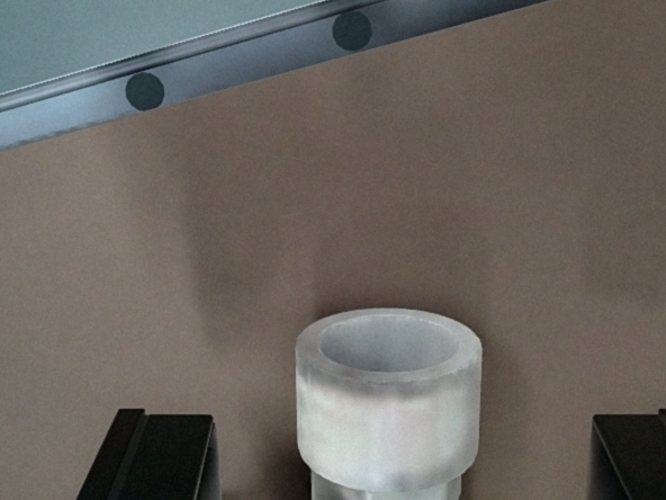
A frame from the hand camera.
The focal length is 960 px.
1. Estimate how much forward motion is left before the fingertips draw level with the point at column 367, row 45. Tell me briefly.
3.2 cm in the pointing direction.
2. How far above or below the gripper's pointing line is the point at column 367, row 45 in the wrist camera image? Answer in a sentence.
It's 6.4 cm up.
3. Looking at the image, how far left or right of the fingertips is the point at column 367, row 45? Tell me briefly.
Should be 0.5 cm left.
4. Looking at the image, is the point at column 568, row 438 situated on the gripper's left or right? Tell me briefly.
Right for the point at column 568, row 438.
5. How should I move — left/right, up/down — so the gripper aims at the point at column 545, row 109? Tell me briefly.
2.9 cm right and 5.2 cm up.
